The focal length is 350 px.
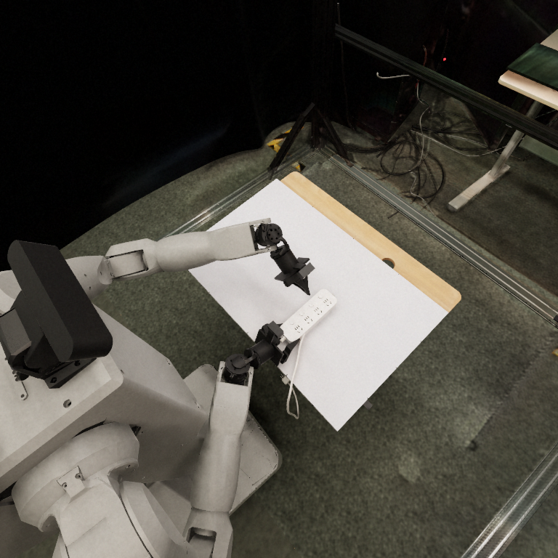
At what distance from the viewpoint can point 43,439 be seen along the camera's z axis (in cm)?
40.3

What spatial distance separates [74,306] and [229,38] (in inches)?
76.69

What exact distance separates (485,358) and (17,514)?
5.784 feet

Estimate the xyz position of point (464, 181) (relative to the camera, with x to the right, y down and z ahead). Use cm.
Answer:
(113.9, -60.0, 212.7)

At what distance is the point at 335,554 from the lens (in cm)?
133.3

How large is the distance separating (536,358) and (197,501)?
5.319 feet

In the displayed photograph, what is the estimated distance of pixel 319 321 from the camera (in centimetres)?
108.9

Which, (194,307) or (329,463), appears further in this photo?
(194,307)

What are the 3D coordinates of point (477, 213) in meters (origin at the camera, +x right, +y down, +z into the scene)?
(1.153, -0.382, 2.012)

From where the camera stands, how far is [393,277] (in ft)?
3.772

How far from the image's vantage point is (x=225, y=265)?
1219 mm

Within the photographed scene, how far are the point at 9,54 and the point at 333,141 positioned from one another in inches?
64.40

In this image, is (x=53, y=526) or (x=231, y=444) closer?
(x=53, y=526)

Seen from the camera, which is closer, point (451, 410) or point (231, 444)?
point (231, 444)

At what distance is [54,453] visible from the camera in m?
0.434

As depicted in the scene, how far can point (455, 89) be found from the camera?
145.2 centimetres

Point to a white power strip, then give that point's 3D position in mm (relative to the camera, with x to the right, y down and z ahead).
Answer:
[317,309], at (119, 97, 1085)

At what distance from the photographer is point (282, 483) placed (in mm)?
1456
